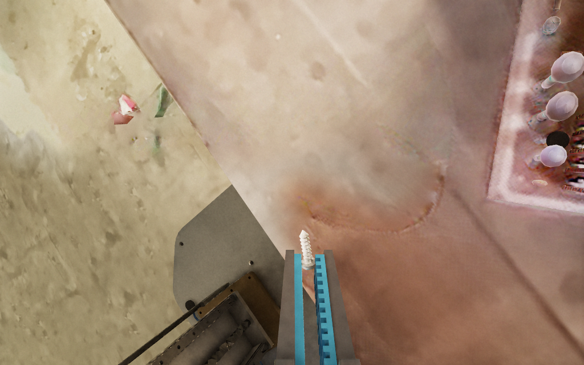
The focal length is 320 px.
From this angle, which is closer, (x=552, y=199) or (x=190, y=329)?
(x=552, y=199)

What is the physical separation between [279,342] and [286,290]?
0.81 inches

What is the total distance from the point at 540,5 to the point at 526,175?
2.97 inches

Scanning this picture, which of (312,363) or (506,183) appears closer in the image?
(506,183)

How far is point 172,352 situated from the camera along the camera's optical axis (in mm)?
513

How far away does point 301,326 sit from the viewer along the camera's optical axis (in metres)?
0.108

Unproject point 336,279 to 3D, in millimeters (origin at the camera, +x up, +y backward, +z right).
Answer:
(-37, -124, 17)

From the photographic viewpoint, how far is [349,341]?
103 mm

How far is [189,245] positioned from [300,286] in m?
0.728

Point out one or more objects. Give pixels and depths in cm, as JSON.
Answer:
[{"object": "screw", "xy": [309, 262], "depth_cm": 13.6}]

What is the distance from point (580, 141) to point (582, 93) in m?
0.020

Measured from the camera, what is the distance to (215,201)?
756mm

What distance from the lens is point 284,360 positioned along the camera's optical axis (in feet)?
0.304

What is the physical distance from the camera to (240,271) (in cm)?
75.4

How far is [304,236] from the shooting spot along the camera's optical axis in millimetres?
133

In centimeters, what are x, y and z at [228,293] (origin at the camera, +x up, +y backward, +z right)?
(-25.8, -75.3, -14.7)

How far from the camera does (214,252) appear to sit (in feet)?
2.532

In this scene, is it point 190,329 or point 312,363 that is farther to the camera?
point 312,363
